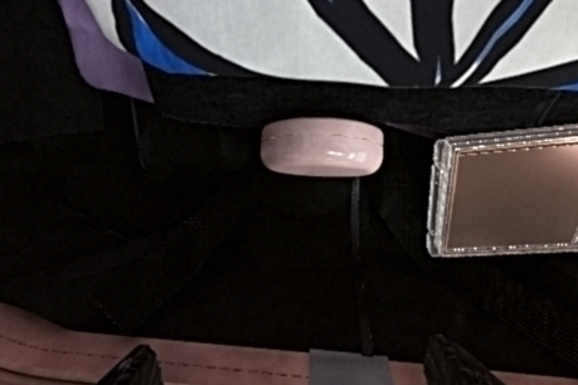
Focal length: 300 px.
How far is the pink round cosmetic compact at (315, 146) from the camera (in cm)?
13.0
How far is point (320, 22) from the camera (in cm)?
8.7
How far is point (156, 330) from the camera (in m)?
0.134
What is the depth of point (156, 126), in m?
0.179
